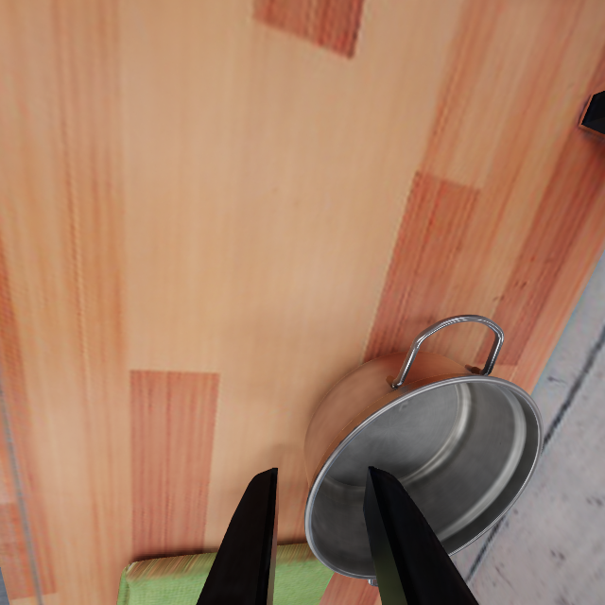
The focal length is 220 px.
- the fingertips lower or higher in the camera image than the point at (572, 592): higher
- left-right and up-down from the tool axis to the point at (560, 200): right by 10.3 centimetres, then up by 11.3 centimetres
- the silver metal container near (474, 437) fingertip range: 8.4 centimetres
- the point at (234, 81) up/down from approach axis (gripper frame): up by 14.0 centimetres
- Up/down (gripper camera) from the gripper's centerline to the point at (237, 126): up
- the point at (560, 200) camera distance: 9.5 centimetres
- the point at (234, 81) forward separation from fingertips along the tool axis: 1.3 centimetres
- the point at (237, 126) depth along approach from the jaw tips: 1.3 centimetres
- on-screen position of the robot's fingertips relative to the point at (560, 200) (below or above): below
